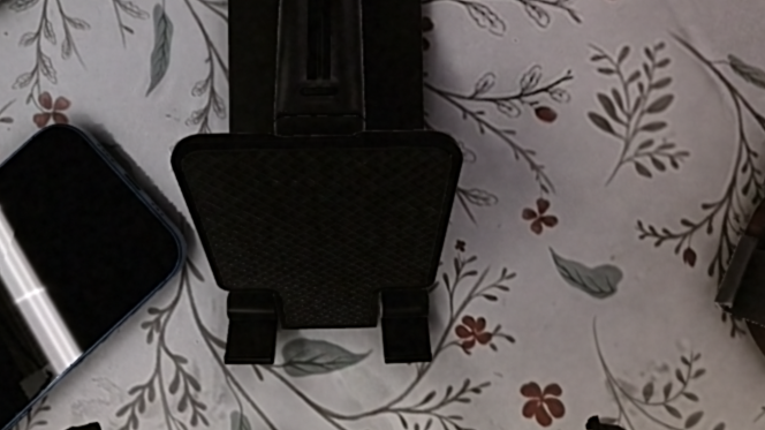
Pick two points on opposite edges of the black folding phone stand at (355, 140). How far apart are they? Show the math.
Actual size ≈ 6.2 cm
Endpoints: (180, 140), (456, 140)
Apparent size = 456 − 180 = 276 px
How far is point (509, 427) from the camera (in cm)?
19.4
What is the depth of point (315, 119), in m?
0.139
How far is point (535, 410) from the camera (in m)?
0.194
